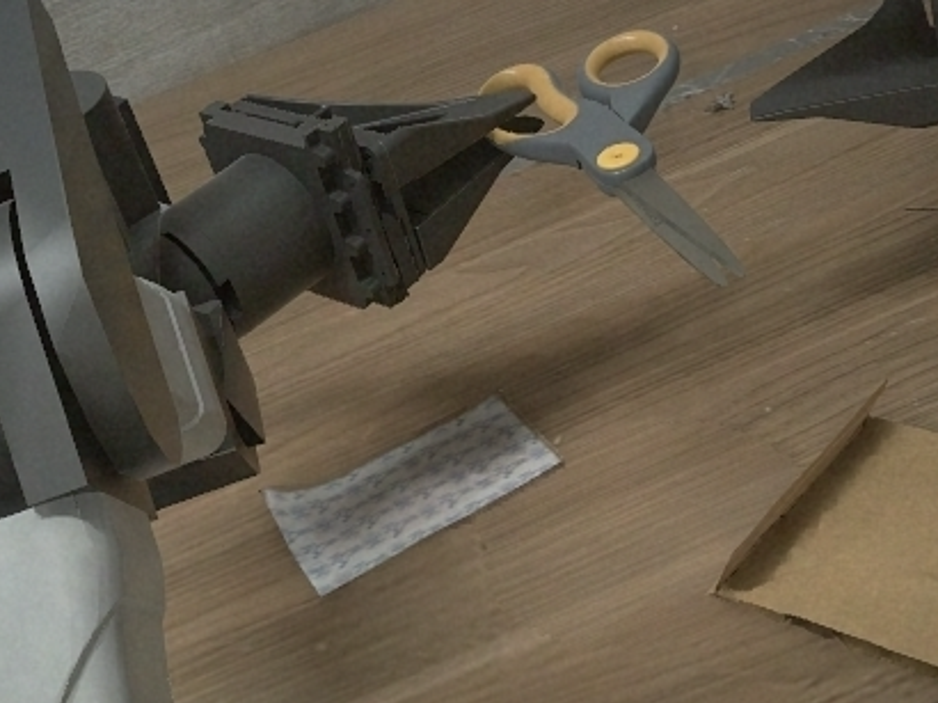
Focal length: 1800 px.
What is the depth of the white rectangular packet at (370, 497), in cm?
82.6
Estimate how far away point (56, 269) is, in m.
0.340
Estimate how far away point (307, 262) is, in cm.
69.6
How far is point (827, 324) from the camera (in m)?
0.816
